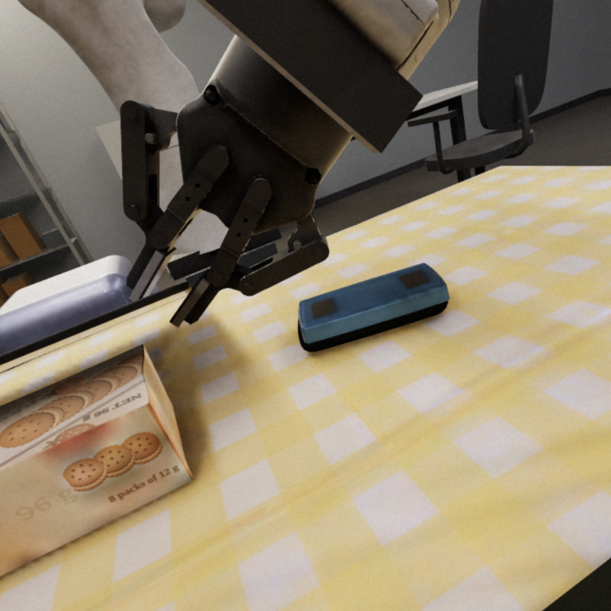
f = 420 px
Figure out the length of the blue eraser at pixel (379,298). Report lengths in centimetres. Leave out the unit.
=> 10.7
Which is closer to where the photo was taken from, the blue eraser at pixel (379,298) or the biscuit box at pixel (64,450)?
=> biscuit box
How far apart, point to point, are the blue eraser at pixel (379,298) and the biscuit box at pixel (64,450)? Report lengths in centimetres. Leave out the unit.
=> 20.8
